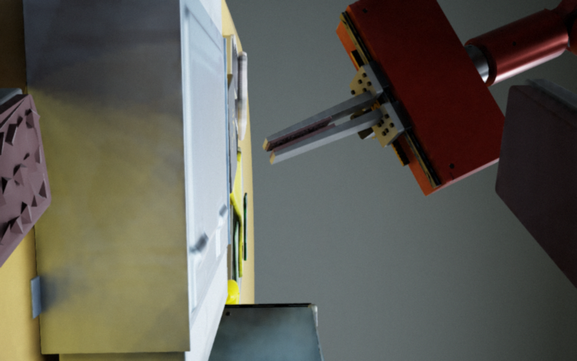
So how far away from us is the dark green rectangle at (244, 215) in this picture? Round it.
34 in
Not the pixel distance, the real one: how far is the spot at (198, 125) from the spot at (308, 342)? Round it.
6 in
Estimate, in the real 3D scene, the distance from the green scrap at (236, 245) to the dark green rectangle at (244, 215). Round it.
3 in
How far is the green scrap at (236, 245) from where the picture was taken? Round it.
32 in
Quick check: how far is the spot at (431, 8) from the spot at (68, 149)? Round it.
15 in
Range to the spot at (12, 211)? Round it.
3 in
